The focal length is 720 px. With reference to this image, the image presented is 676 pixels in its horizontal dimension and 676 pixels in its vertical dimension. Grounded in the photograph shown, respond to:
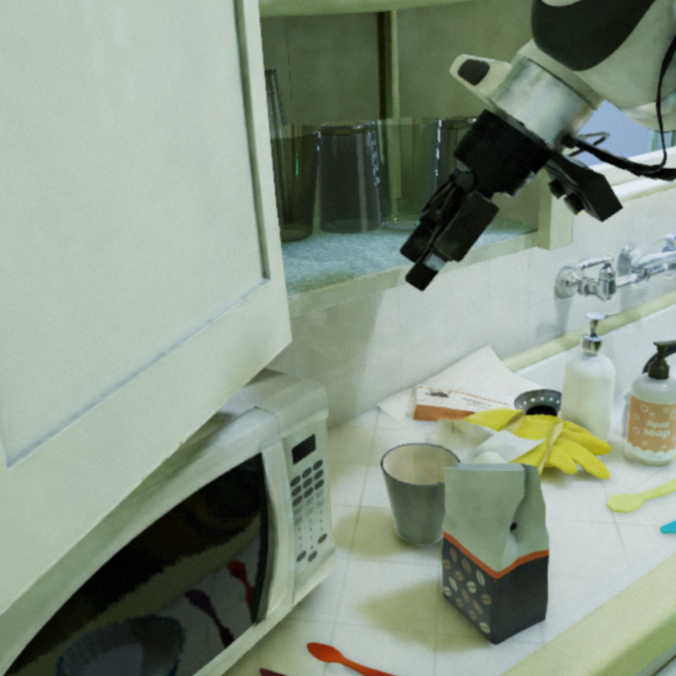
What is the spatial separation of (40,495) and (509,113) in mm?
483

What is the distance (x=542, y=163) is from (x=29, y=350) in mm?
477

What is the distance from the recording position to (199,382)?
525mm

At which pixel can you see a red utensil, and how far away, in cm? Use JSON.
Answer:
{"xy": [326, 651], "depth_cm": 77.0}

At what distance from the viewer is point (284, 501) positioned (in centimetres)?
72.0

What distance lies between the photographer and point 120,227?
432mm

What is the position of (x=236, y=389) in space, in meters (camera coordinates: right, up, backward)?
(-0.083, -0.042, -0.580)

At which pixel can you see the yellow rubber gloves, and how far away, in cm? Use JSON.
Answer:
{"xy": [573, 446], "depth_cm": 105.4}

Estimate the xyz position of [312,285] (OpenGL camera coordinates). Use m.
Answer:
(-0.027, 0.056, -0.757)

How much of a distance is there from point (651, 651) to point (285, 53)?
0.851 m

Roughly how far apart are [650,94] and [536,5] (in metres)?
0.109

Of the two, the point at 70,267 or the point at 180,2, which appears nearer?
the point at 70,267

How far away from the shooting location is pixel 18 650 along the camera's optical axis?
51.6cm

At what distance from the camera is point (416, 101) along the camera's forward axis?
107.1cm

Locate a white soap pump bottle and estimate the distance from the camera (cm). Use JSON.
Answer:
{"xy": [586, 386], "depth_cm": 108.5}

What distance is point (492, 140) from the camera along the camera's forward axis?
63.7cm

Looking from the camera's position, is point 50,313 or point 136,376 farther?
point 136,376

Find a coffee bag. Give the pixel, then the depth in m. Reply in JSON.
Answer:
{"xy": [503, 579], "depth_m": 0.749}

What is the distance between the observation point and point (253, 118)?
1.878 feet

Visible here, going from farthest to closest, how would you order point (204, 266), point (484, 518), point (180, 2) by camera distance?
point (484, 518) > point (204, 266) > point (180, 2)

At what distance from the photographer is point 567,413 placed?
1.124m
